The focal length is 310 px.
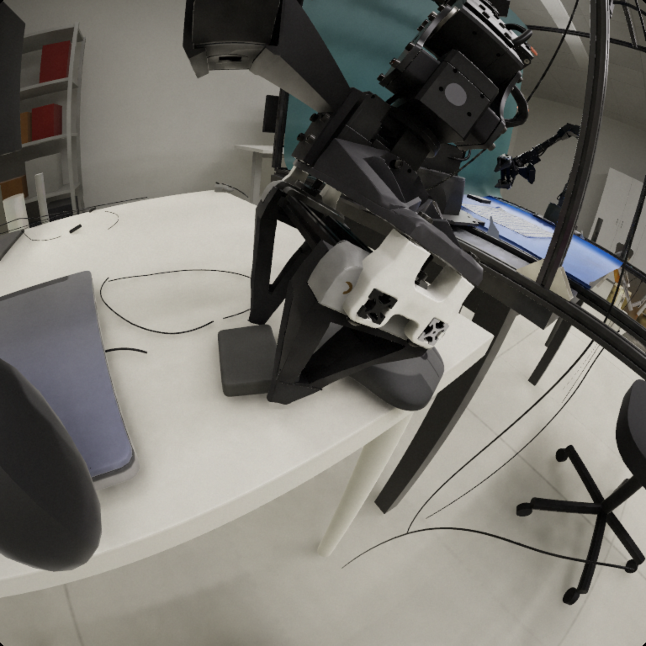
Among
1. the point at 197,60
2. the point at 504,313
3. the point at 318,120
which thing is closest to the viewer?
the point at 197,60

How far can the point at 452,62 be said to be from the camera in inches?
3.48

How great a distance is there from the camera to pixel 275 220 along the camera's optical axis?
0.185m

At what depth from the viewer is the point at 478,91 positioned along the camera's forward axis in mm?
94

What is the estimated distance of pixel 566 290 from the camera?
0.278 m

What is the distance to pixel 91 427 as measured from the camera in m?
0.116

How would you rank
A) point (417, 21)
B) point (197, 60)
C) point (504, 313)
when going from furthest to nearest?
point (417, 21) → point (504, 313) → point (197, 60)

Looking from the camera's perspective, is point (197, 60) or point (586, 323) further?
point (586, 323)

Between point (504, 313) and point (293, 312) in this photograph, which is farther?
point (504, 313)

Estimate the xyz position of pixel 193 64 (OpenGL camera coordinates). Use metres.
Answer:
(-0.047, 0.094, -0.080)

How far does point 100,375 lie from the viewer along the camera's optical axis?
0.471ft

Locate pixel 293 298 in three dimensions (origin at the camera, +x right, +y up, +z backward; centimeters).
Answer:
(-1.0, 0.9, -11.1)

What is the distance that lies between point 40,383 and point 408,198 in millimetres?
225

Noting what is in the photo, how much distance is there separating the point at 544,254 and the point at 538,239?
19.1 cm

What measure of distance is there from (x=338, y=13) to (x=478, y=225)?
27.49 inches

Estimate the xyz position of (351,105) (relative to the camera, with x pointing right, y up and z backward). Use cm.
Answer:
(1.2, 9.1, -10.9)

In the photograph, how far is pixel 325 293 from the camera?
0.304 feet

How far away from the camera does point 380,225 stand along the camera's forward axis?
1.668 ft

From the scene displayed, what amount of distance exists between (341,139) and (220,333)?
0.142 m

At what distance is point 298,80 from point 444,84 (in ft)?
0.191

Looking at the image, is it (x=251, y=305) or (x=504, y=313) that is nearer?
(x=251, y=305)

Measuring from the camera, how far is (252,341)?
0.653 feet

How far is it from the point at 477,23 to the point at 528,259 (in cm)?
44.8
